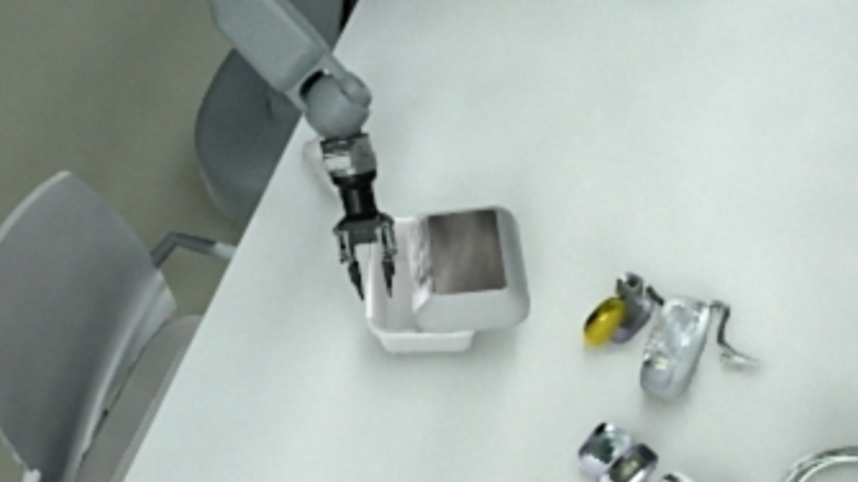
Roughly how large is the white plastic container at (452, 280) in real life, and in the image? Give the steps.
Physical span ≈ 17.4 cm
Opposite edges: (410, 275), (524, 263)
Span in the image = sqrt((524 - 410)^2 + (275 - 263)^2) = 115 px
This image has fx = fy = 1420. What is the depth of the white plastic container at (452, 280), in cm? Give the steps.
Depth = focal length * physical span / span in the image = 1420 * 17.4 / 115 = 214.9 cm
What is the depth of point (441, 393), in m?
2.148
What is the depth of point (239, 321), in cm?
223.5
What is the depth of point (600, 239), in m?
2.308
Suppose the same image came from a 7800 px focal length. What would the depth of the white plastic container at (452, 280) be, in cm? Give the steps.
Depth = focal length * physical span / span in the image = 7800 * 17.4 / 115 = 1180.2 cm
